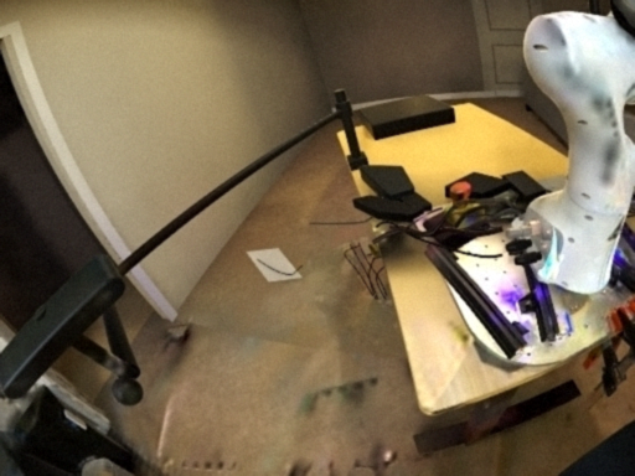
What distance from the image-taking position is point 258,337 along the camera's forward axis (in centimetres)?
150.5

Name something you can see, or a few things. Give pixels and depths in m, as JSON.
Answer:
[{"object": "white card", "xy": [270, 275], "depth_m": 1.871}, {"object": "black container", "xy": [83, 441], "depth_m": 0.831}]

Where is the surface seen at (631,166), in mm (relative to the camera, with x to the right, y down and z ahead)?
(386, -88, 213)

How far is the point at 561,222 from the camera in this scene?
1.123 feet

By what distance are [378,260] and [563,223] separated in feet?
4.512

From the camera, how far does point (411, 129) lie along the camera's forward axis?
3.506 feet

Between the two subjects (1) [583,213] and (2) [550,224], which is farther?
(2) [550,224]

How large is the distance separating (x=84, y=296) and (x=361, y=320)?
4.410 feet

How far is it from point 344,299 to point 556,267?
125.0 cm

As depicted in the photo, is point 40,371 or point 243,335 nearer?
point 40,371

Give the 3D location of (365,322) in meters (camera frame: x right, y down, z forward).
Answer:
(0.231, 0.412, 1.398)

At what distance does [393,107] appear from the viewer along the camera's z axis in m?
1.185

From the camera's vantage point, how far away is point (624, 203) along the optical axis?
24.2cm

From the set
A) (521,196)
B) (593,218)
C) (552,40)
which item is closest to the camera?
(552,40)

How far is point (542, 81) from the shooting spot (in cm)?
22.6

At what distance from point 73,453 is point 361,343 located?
148.7cm

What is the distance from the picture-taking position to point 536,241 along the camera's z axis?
0.425m

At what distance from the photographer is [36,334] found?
0.517ft
